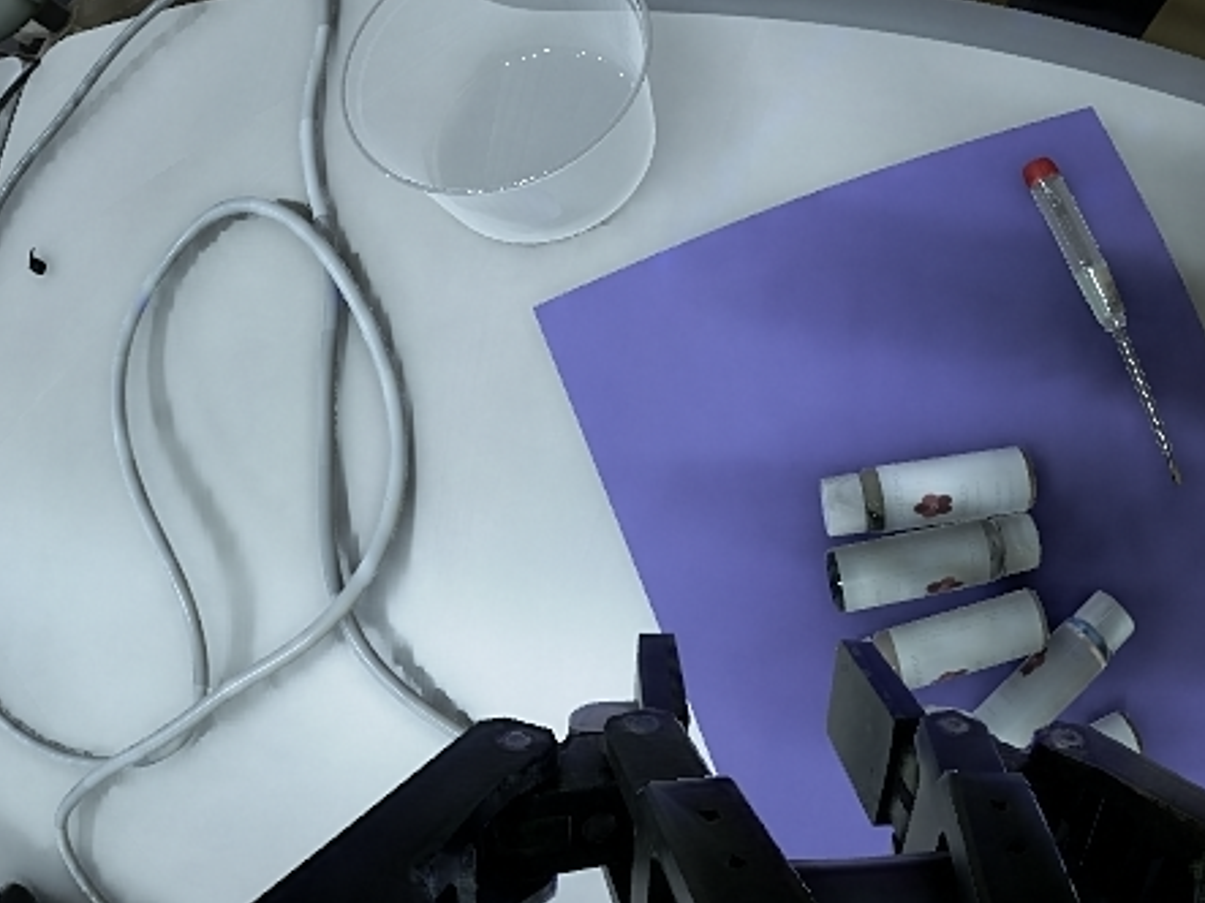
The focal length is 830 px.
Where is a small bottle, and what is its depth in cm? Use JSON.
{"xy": [961, 561], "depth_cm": 27.1}
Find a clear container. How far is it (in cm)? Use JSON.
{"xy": [501, 145], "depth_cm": 32.7}
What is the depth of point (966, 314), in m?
0.292
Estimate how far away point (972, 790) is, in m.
0.093
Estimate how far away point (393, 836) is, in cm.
8.9
